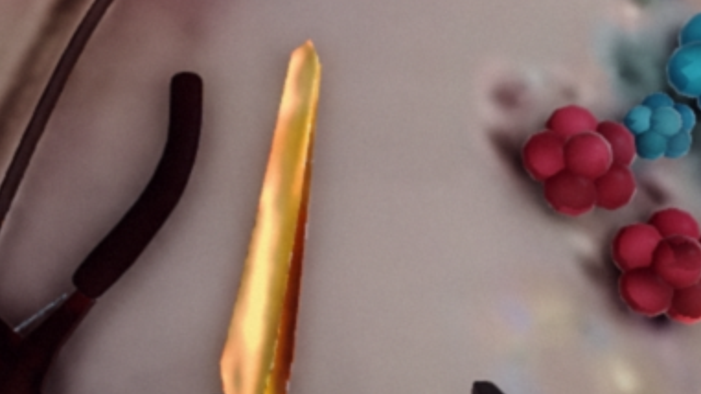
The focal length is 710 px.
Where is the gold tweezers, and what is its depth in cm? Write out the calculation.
Pixel: (251, 341)
Endpoints: (239, 283), (299, 295)
Size in the image = √((299 - 239)² + (295 - 283)²) = 61 px
Actual size ≈ 1.5 cm
Distance = focal length · actual size / size in the image = 710 · 1.5 / 61 = 17.5 cm
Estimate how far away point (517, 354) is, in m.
0.170
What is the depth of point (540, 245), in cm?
17.7
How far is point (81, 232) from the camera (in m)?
0.179
